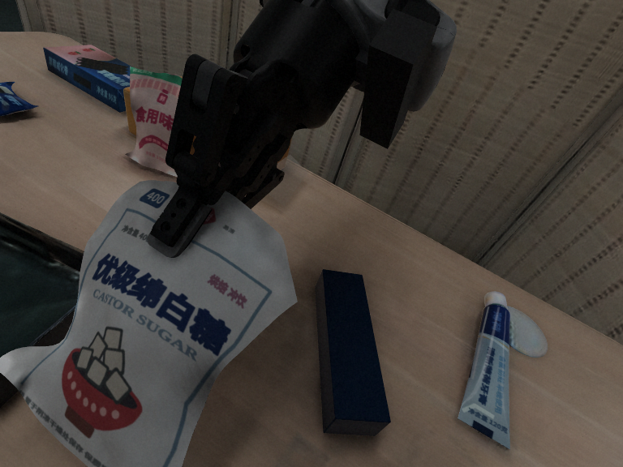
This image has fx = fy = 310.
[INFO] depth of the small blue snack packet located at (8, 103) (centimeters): 47.7
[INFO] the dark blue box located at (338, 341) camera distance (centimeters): 30.8
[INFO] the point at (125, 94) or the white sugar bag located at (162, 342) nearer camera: white sugar bag located at (162, 342)
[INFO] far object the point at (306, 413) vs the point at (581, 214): point at (581, 214)
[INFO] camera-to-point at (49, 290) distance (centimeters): 30.1
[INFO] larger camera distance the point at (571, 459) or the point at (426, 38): point at (571, 459)
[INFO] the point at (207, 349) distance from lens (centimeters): 17.9
